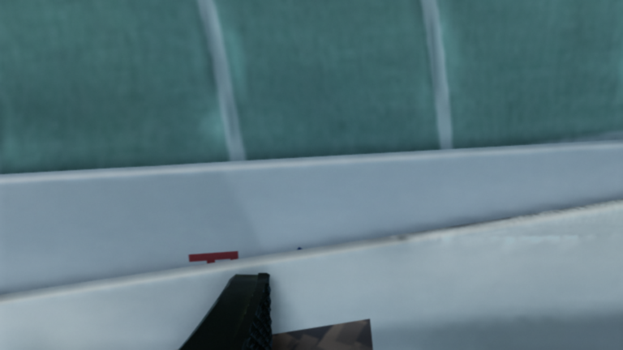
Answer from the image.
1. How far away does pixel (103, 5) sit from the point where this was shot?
Roughly 4 in
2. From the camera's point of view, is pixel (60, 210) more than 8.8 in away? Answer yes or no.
No
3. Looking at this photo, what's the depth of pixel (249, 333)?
Roughly 4 in
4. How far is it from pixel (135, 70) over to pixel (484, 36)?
Roughly 2 in
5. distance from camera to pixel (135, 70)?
Roughly 4 in
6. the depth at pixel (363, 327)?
Roughly 5 in
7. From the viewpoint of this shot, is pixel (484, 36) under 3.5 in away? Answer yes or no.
No
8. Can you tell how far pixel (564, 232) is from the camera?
Roughly 5 in
